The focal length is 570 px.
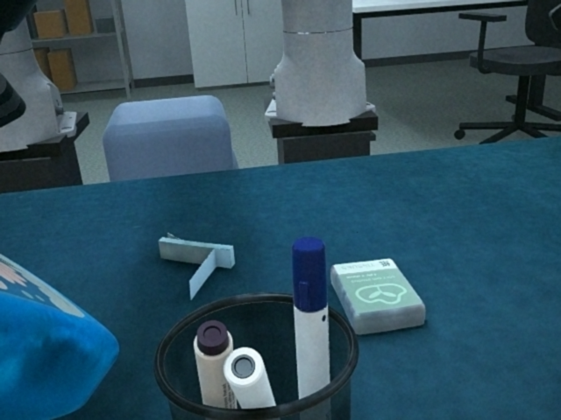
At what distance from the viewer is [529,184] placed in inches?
26.14

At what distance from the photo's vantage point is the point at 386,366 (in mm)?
384

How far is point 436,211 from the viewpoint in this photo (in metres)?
0.609

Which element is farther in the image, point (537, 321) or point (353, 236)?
point (353, 236)

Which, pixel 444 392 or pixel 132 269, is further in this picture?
pixel 132 269

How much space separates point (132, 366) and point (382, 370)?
0.174 metres

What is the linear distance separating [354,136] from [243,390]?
74.1 centimetres

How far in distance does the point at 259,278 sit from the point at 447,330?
0.546 ft

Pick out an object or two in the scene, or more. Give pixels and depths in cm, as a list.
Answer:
- white marker (316, 356): 26.2 cm

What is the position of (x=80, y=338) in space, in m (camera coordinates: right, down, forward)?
(-0.100, 0.064, 0.282)

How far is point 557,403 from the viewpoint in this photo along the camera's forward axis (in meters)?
0.344

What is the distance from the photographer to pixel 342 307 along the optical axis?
1.483 feet

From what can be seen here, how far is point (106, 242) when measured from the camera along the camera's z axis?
0.585 metres

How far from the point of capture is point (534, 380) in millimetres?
364

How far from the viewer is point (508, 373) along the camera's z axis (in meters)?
0.371

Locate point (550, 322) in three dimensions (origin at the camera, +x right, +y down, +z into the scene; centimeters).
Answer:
(19.9, 8.3, 41.8)

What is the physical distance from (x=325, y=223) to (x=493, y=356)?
247mm

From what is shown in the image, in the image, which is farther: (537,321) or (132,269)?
(132,269)
